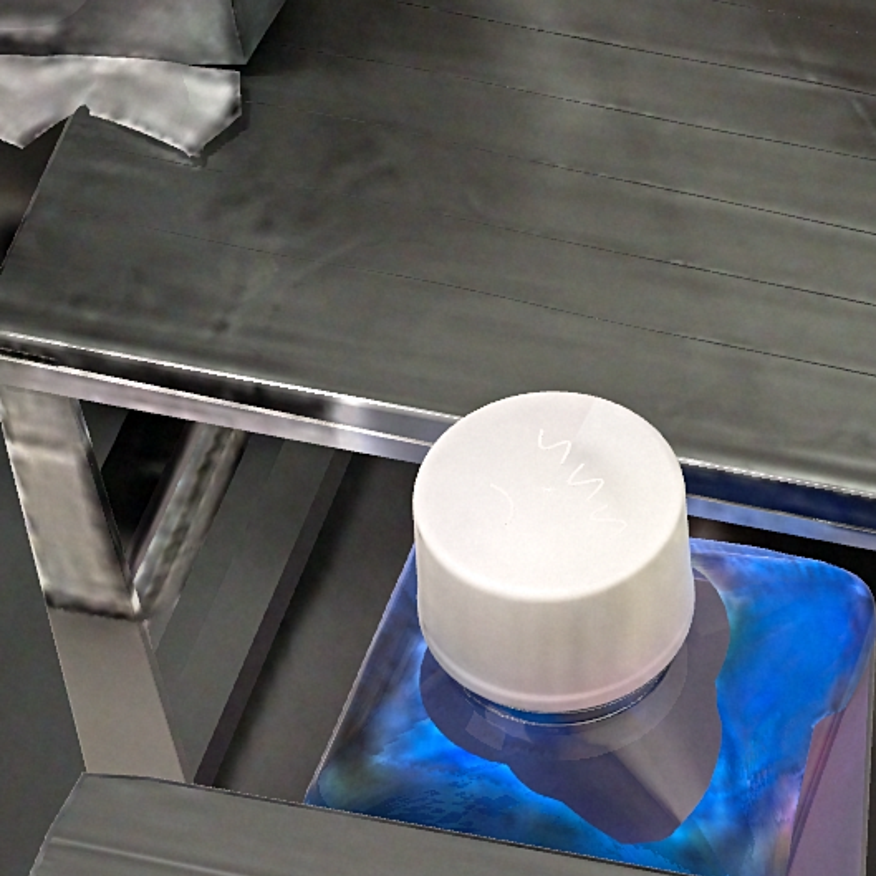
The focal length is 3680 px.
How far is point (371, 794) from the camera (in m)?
0.539
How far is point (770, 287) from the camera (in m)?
0.587
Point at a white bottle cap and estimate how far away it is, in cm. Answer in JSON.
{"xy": [610, 592], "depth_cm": 50.8}
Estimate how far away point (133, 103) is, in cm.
61.8
